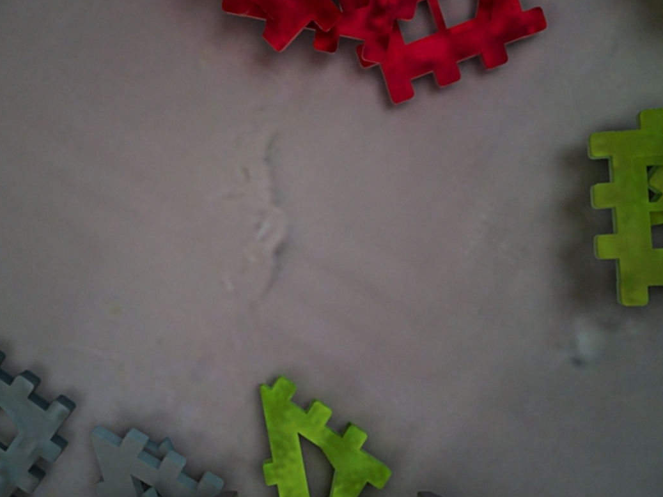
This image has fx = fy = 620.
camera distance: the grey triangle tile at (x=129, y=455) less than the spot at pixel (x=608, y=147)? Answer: no
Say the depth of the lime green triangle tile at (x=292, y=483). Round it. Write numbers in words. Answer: twenty centimetres
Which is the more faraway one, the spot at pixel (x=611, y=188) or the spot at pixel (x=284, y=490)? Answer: the spot at pixel (x=284, y=490)
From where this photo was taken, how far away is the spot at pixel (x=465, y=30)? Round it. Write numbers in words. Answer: eighteen centimetres
